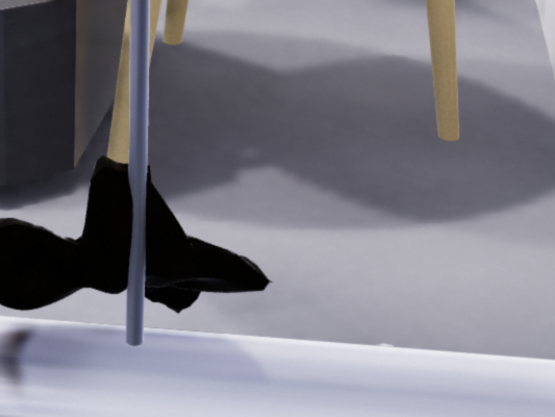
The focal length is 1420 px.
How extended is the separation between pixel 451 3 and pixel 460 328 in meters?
0.502

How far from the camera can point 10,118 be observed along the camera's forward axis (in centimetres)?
155.1

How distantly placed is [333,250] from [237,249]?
0.108m

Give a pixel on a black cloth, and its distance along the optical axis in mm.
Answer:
(15, 278), 1205 mm

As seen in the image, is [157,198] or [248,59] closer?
[157,198]

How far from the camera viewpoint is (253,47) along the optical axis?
210.9cm

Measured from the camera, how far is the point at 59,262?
1.212m

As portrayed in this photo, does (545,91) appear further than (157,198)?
Yes

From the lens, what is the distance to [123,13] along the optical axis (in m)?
1.804

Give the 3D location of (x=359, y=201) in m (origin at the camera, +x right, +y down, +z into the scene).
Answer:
(0.099, -0.008, 1.698)

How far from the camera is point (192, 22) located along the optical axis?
2180mm

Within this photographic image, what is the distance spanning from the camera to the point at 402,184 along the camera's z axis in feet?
5.737

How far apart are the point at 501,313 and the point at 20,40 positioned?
58.8 centimetres

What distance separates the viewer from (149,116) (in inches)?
73.40

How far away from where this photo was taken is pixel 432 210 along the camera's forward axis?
169.4 centimetres

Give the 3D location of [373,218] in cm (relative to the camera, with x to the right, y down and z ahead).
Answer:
(11.2, 1.2, 166.3)

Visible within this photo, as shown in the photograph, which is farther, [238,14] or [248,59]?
[238,14]

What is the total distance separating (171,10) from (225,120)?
0.265 meters
